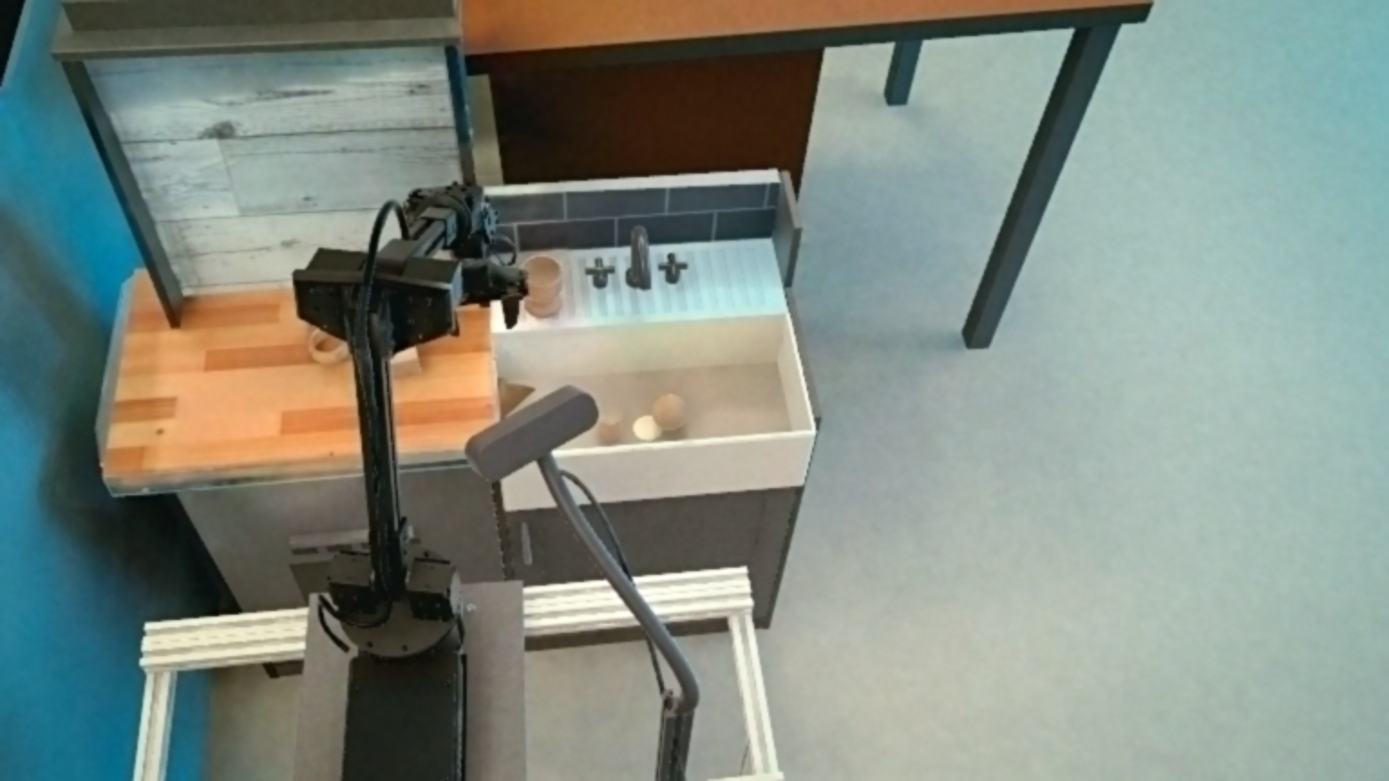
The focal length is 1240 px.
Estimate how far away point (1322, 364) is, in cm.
212.3
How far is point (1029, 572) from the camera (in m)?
1.855
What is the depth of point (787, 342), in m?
1.426
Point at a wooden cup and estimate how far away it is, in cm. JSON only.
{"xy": [543, 286], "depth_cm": 135.0}
